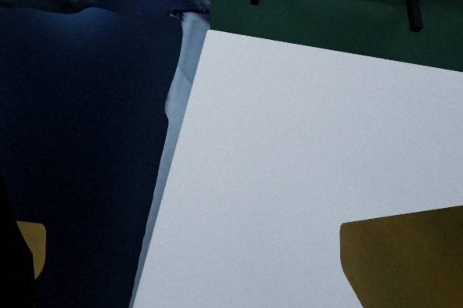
Does the spot at (105, 231) appear on the left or right relative to the tool tip? Format: JSON -> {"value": "left"}
Determine whether the spot at (95, 271) is positioned to the right of the gripper in the frame. Format: JSON -> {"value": false}
What is the distance that the fingertips are from the spot at (87, 166)? Give it in centimetres. Format: JSON -> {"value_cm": 30.1}
How much do I need to move up or down, in my own frame, to center the gripper on the spot at (95, 271)? Give it in centimetres. Format: JSON Count up as positive. -> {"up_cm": -11.8}
How deep is the spot at (95, 271) relative to the fingertips, in the gripper's pointing direction? Give it in centimetres. Format: JSON -> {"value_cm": 22.2}
Report the distance the spot at (105, 231) lies ahead of the fingertips along the gripper's heading. Give it in centimetres. Format: JSON -> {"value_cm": 23.1}
